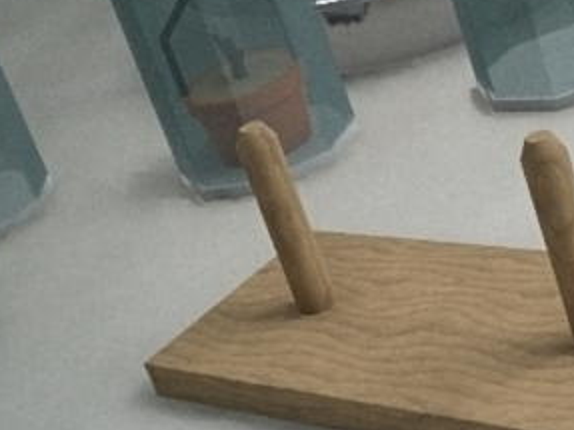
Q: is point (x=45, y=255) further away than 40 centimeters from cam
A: yes
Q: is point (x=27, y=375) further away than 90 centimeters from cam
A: no
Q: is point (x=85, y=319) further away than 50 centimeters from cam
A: yes
